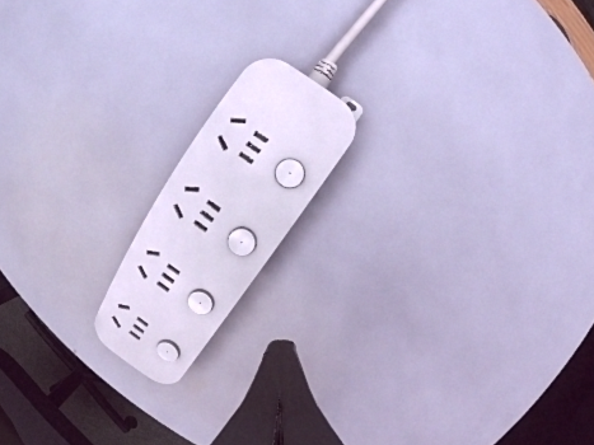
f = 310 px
Prompt: distance from camera to the white power strip @ <190, 238>? Answer in a sentence.
Response: Measured from the camera, the white power strip @ <190, 238> is 152 mm away.

Prompt: Now find how far the white power strip @ <190, 238> is from the point at <75, 260>. Answer in a sentence.
Response: The distance separating the point at <75, 260> and the white power strip @ <190, 238> is roughly 113 mm.

Prompt: If I'm looking through this camera, how far away is the point at <244, 244>? Answer in a sentence.
Response: In camera coordinates, the point at <244, 244> has a depth of 152 mm.

Prompt: Please tell me the depth of the point at <181, 187> as seen from the camera. Answer in a sentence.
Response: The distance between the lens and the point at <181, 187> is 148 mm.

Prompt: How far does the point at <280, 341> lie from the point of view of this shot? Answer in a sentence.
Response: In this image, the depth of the point at <280, 341> is roughly 91 mm.

Prompt: In this picture, how far from the camera is the point at <299, 13>? Answer in a sentence.
Response: Seen from the camera, the point at <299, 13> lies at a depth of 164 mm.

Prompt: Distance from the point at <280, 341> to the point at <146, 268>? Answer in a sentence.
Response: Measured in 3D, the distance from the point at <146, 268> to the point at <280, 341> is 100 mm.

Prompt: is the point at <146, 268> nearer to camera compared to the point at <75, 260>
Response: yes

